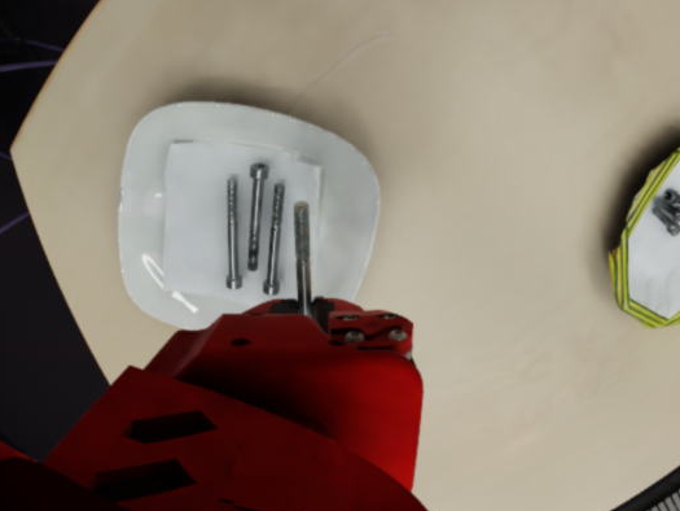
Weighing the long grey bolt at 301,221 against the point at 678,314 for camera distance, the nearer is the long grey bolt at 301,221.
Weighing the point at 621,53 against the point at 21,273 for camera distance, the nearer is the point at 621,53.
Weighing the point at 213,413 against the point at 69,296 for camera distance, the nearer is the point at 213,413.
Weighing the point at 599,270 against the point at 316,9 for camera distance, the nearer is the point at 316,9.
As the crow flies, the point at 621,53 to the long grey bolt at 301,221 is 8.6 in.
